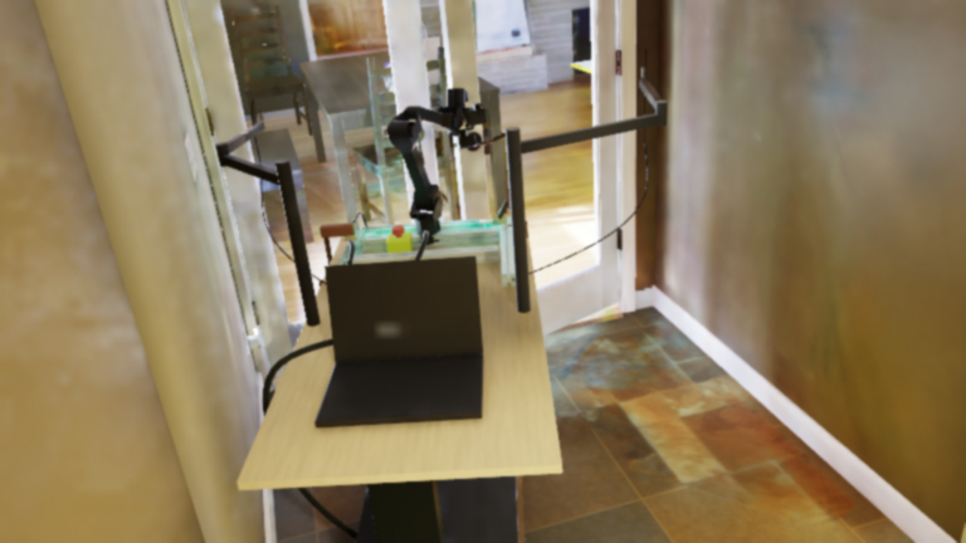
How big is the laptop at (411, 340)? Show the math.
Actual span ≈ 33.8 cm
Edges: (333, 345), (481, 337)
Span in the image = √((481 − 333)² + (345 − 337)²) = 148 px
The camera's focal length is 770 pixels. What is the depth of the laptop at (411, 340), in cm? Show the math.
Distance from the camera = focal length × actual span ÷ span in the image = 770 × 33.8 ÷ 148 = 175.9 cm
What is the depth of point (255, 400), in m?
2.77
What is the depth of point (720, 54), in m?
2.59
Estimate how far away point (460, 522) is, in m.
2.07
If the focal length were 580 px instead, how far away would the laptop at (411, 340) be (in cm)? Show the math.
Distance from the camera = focal length × actual span ÷ span in the image = 580 × 33.8 ÷ 148 = 132.5 cm
